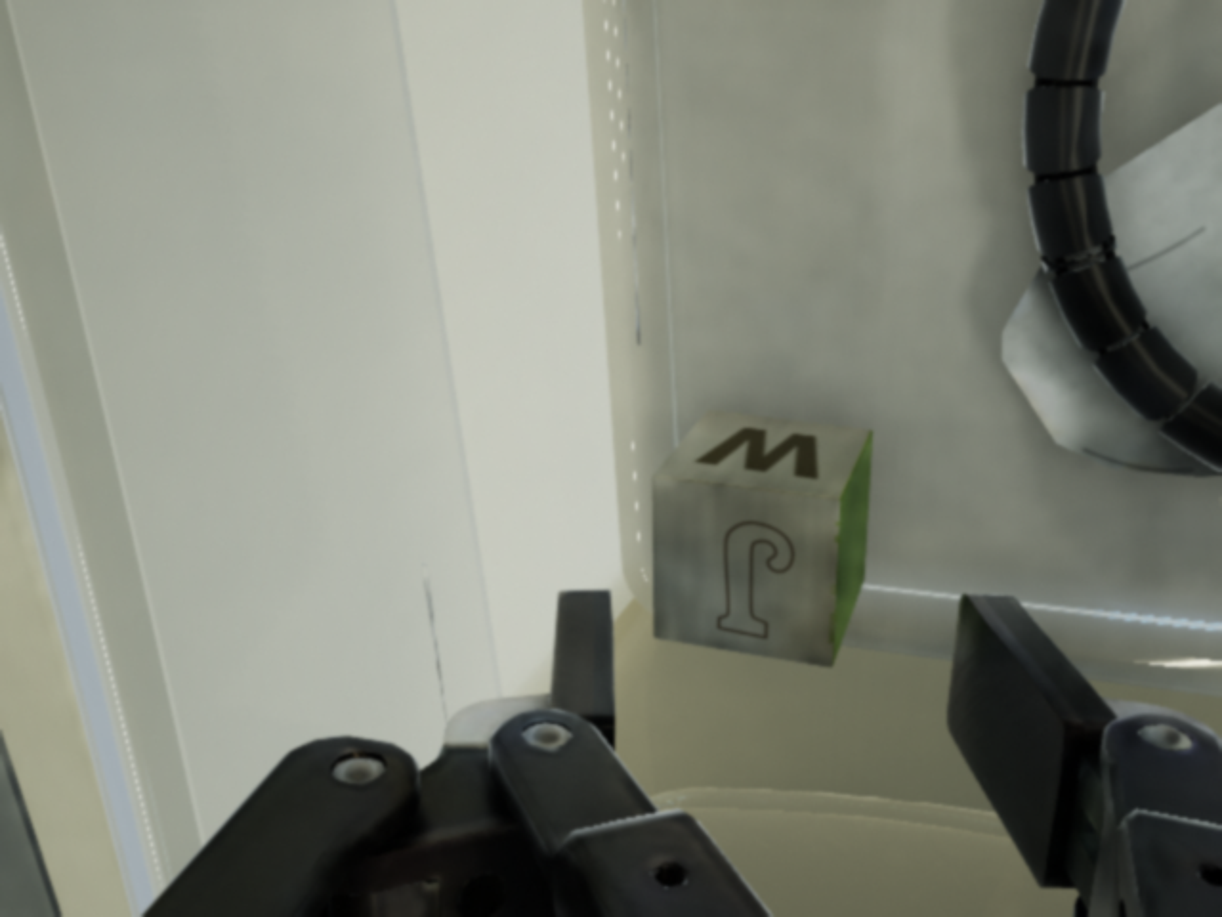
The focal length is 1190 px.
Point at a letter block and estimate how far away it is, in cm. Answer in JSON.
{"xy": [766, 575], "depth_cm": 18.3}
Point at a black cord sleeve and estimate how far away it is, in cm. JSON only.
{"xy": [1150, 386], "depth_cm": 17.3}
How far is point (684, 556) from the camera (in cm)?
18.6
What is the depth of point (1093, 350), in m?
0.175
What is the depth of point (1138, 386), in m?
0.173
